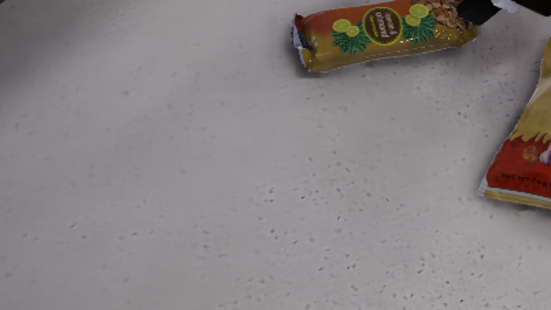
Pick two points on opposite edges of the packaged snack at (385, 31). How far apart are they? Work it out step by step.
Actual size ≈ 3.8 cm
Edge pixels: (381, 2), (389, 57)
Apparent size = √((389 - 381)² + (57 - 2)²) = 56 px
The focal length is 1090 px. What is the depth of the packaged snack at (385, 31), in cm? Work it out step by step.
Depth = focal length · actual size / apparent size = 1090 · 3.8 / 56 = 74.0 cm
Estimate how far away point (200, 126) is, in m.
0.705
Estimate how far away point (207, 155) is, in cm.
69.3
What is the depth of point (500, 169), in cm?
67.4
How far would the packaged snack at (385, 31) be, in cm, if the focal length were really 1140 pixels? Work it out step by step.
Depth = focal length · actual size / apparent size = 1140 · 3.8 / 56 = 77.4 cm
